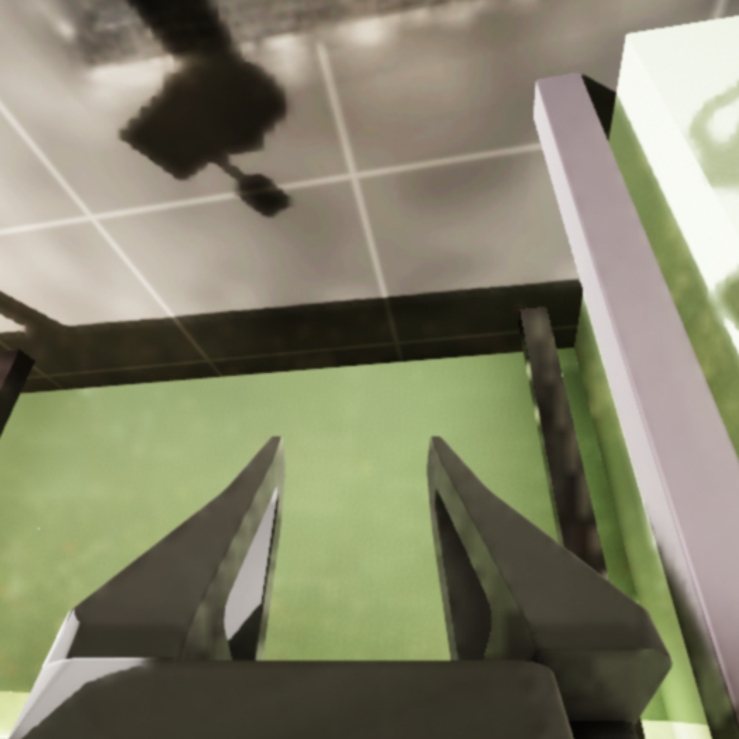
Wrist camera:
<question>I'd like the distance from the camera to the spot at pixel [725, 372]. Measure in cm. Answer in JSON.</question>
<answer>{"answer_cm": 44.9}</answer>
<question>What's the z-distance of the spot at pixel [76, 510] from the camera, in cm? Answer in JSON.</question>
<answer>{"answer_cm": 110.4}</answer>
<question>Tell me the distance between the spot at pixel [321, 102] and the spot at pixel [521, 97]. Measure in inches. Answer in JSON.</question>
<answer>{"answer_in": 9.8}</answer>
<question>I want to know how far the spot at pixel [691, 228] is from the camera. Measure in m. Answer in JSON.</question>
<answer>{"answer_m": 0.474}</answer>
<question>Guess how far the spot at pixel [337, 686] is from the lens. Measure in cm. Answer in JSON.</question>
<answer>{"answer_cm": 7.0}</answer>
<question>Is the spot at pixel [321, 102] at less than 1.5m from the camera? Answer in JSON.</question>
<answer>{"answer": true}</answer>
